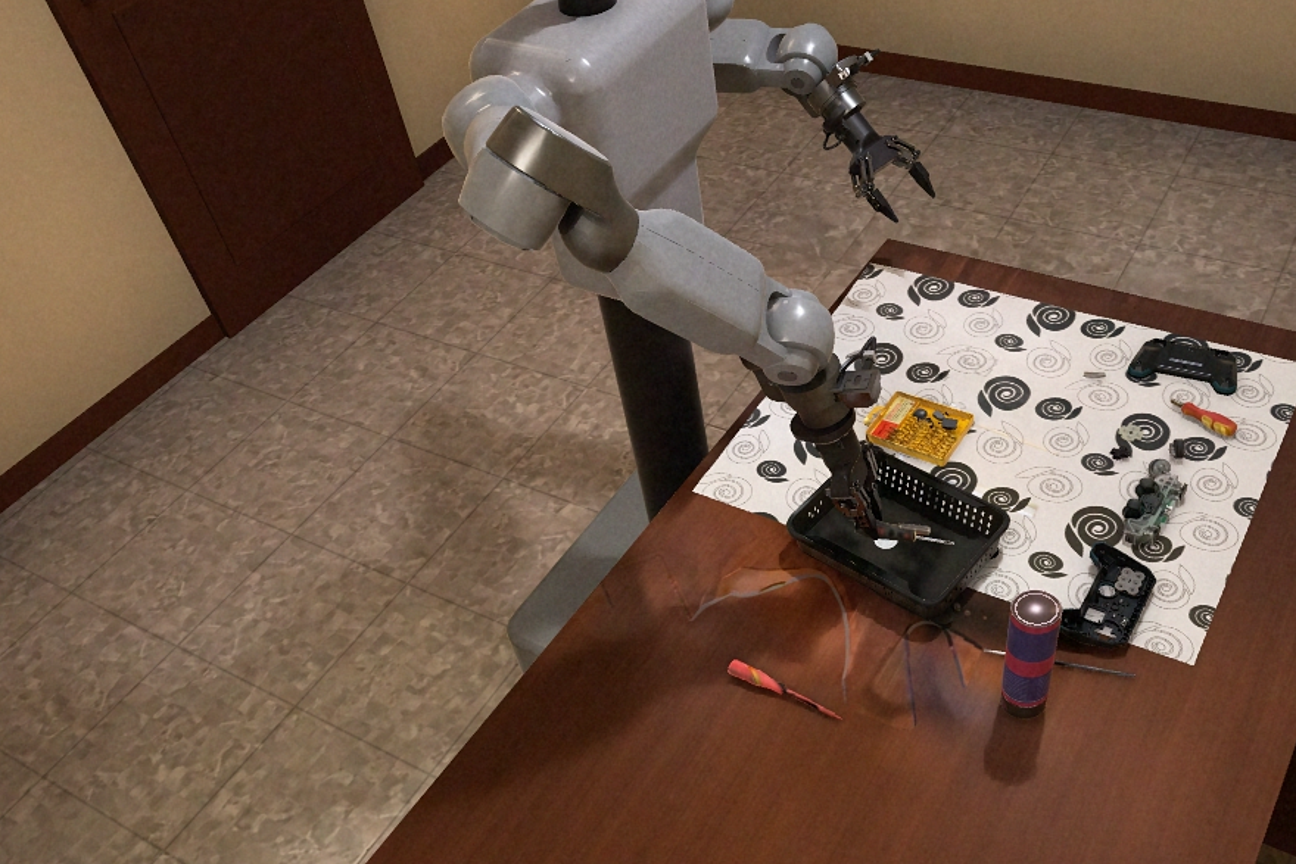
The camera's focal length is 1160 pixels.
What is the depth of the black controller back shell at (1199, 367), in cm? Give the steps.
Real span ~ 14.4 cm
Edges: (1135, 355), (1236, 375)
Span in pixels = sqrt((1236 - 1135)**2 + (375 - 355)**2) = 103 px
Distance from the camera = focal length * real span / span in pixels = 1160 * 14.4 / 103 = 162.2 cm
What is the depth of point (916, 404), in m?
1.753
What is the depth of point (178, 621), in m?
2.718
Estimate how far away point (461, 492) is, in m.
2.908
